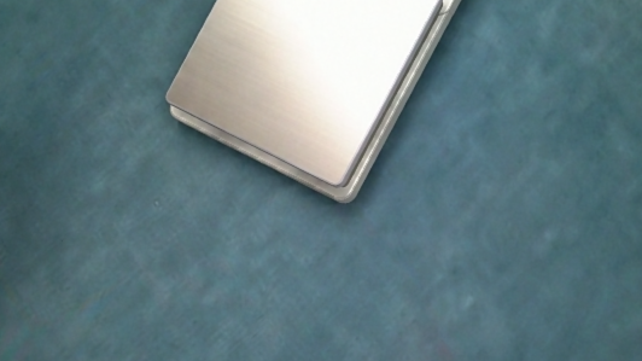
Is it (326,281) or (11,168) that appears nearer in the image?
(326,281)

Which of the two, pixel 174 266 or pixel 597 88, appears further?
pixel 174 266

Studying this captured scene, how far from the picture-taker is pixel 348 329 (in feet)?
2.708

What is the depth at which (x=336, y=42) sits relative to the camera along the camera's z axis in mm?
843

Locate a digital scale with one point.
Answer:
(307, 19)

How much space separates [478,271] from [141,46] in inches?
8.22

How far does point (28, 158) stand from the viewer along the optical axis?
915 mm

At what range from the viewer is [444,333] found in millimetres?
807

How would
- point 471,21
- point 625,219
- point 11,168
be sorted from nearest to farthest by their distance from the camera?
1. point 625,219
2. point 471,21
3. point 11,168

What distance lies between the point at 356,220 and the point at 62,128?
165 millimetres

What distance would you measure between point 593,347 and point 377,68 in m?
0.155

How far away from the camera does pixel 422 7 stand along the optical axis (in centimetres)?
83.0

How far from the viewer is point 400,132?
84.0 centimetres

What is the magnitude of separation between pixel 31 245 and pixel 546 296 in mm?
257

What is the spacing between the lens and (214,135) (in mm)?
866

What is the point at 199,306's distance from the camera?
2.812 feet

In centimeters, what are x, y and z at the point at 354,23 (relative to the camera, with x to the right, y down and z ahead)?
(1.5, -7.0, 84.2)

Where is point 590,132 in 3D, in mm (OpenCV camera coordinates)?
(114, -20, 805)
